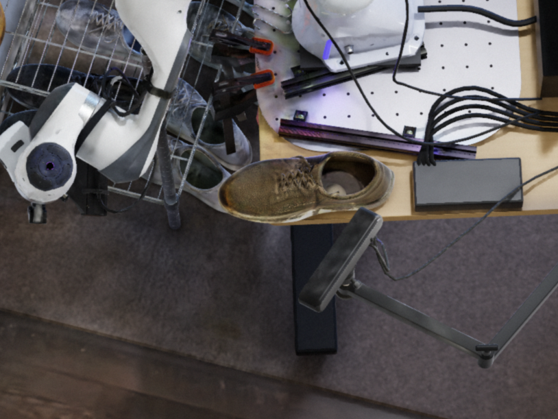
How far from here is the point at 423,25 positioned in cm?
462.6

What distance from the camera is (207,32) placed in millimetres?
5464

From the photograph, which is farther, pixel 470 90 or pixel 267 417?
pixel 267 417

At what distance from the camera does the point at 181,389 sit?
5305 millimetres

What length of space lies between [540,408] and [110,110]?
1.49 meters

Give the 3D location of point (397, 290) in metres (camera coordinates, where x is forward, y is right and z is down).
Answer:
(5.352, 0.230, 0.157)

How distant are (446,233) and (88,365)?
745 millimetres

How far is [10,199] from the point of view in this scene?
17.835 ft

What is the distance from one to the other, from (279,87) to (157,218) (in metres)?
0.84

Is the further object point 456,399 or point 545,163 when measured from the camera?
point 456,399

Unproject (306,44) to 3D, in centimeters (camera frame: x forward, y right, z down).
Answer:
(461.4, 4.7, -27.7)

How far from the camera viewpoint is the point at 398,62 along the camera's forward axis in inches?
173.44

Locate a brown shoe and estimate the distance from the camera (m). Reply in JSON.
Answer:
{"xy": [240, 196], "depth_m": 4.524}

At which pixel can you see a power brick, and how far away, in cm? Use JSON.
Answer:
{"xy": [441, 181], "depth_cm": 454.5}

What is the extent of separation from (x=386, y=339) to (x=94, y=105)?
1.39 m

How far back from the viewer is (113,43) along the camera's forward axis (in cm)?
531.8

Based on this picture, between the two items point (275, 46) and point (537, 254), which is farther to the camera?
point (537, 254)

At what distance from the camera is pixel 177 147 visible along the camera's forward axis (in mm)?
5354

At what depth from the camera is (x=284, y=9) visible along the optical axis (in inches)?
184.48
